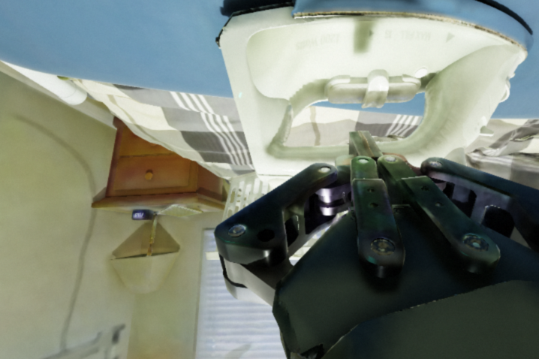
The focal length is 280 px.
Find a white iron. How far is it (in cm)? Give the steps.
Position in the image: (465, 36)
Edges: (231, 88), (517, 64)
Size in the image = √((517 - 231)² + (88 - 64)²) = 287 px
Real size ≈ 21.2 cm
Distance from the camera = focal length · real size / size in the image = 280 · 21.2 / 287 = 20.7 cm
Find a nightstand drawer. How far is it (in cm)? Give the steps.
Position in the image: (143, 173)
Edges: (115, 174), (189, 170)
Size in the image = √((189 - 115)² + (174 - 170)²) = 74 px
Real size ≈ 47.9 cm
Distance from the camera = focal length · real size / size in the image = 280 · 47.9 / 74 = 181.2 cm
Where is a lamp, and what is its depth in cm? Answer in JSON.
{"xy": [150, 266], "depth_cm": 175.2}
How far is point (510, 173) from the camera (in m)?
0.674
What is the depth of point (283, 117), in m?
0.203
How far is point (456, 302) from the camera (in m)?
0.041
